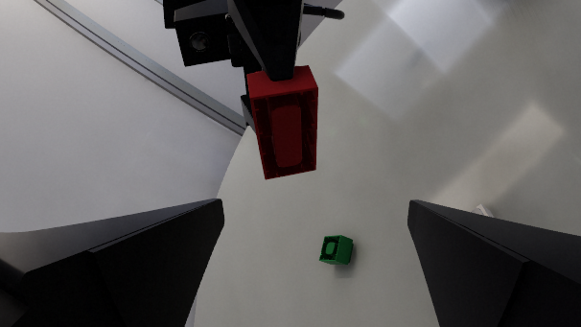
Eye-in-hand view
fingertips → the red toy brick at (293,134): 6.2 centimeters
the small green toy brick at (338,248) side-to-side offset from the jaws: right by 1.7 centimeters
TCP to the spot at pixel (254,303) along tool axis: 27.3 centimeters
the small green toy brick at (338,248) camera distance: 32.0 centimeters
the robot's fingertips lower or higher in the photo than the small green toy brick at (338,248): higher
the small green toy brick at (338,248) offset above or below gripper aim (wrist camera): down by 15.2 centimeters
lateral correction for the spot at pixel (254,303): left
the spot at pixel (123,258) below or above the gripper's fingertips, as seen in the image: below
